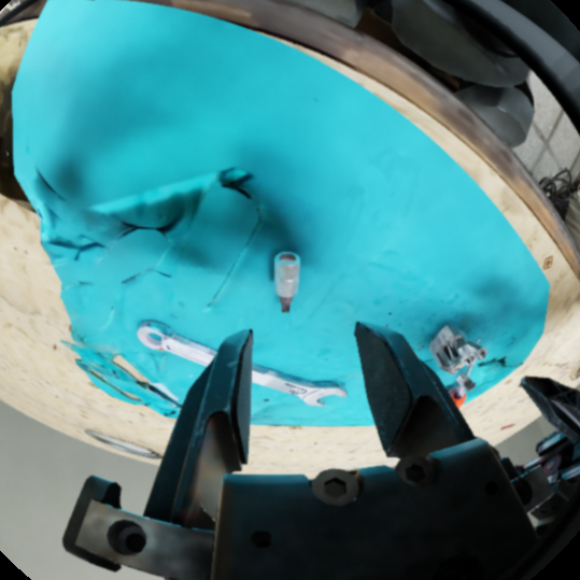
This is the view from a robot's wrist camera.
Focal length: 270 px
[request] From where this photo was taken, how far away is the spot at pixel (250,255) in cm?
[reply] 12.9
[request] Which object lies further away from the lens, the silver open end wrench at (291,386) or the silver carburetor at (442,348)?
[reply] silver open end wrench
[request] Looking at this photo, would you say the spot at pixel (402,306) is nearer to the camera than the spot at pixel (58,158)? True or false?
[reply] False
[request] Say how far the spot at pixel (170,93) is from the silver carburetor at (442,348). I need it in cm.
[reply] 22.0
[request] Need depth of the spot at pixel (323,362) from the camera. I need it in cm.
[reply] 19.0
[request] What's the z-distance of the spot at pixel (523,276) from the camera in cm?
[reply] 14.9
